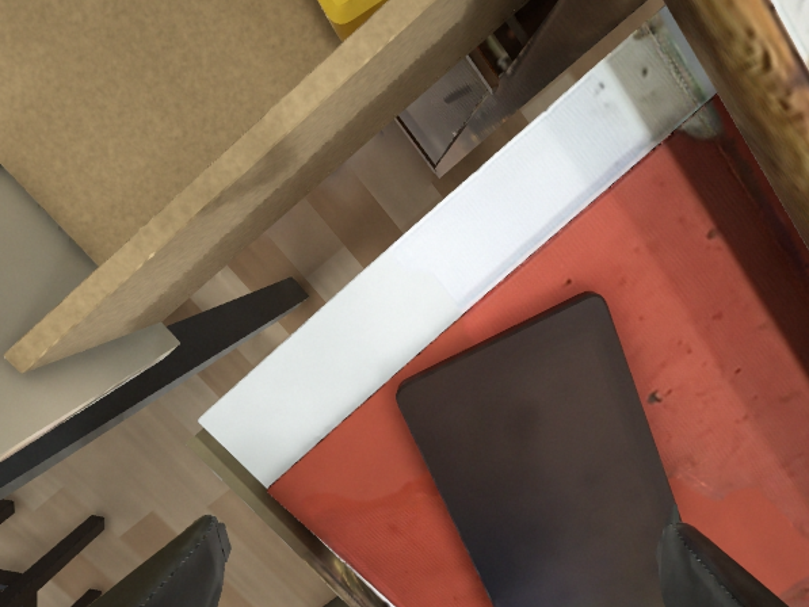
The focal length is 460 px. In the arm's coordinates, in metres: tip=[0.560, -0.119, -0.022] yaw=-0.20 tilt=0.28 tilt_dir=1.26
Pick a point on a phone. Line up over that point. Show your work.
Phone: at (526, 503)
Going straight down, the gripper lands at: (438, 411)
Error right in the picture ≈ 0.032 m
Error up in the picture ≈ -0.034 m
Picture right, in the arm's axes = (cos(yaw), sin(yaw)) = (cos(-0.20), sin(-0.20)) = (0.980, -0.199)
Picture up, in the arm's axes = (-sin(yaw), cos(yaw)) = (0.199, 0.980)
Move = error right × picture right + error up × picture up = 0.032 × (0.980, -0.199) + (-0.034) × (0.199, 0.980) = (0.025, -0.040) m
New position = tip + move = (0.560, -0.119) + (0.025, -0.040) = (0.585, -0.159) m
Distance to move = √(0.025² + (-0.040)²) = 0.047 m
Lined up before the move (within 0.02 m)? 0.047 ≥ 0.02, so no
